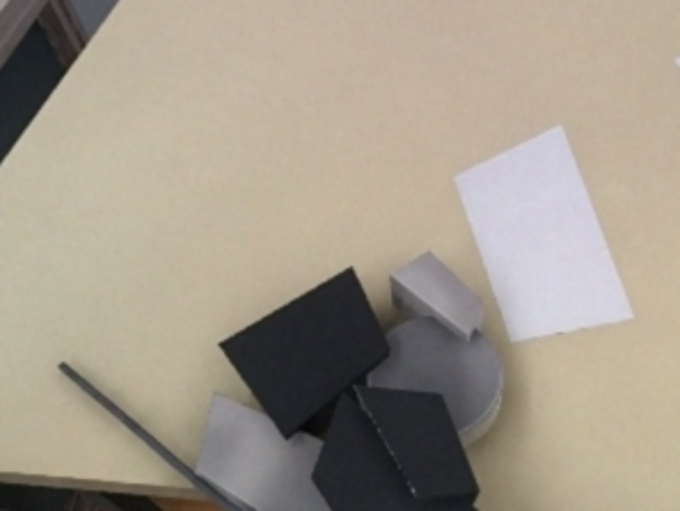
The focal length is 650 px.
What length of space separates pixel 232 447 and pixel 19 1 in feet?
2.27

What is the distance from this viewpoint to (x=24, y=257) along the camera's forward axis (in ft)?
1.39

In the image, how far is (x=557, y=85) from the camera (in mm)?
465

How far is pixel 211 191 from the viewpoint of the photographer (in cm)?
44.1

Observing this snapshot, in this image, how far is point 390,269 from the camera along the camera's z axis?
0.38m

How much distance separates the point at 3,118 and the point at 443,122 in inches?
23.07

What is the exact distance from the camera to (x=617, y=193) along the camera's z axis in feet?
1.30

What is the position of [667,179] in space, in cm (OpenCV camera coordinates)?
(20.5, -4.6, 39.8)

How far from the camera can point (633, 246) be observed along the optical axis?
37.0 cm

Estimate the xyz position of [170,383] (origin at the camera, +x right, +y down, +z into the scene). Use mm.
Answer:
(-90, 71, 353)

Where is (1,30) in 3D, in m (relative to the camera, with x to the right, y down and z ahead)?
(-0.375, -0.245, 0.778)

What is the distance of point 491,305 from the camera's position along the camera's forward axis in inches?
14.06

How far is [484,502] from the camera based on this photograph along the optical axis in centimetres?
29.0

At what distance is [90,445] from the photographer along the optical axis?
0.34m
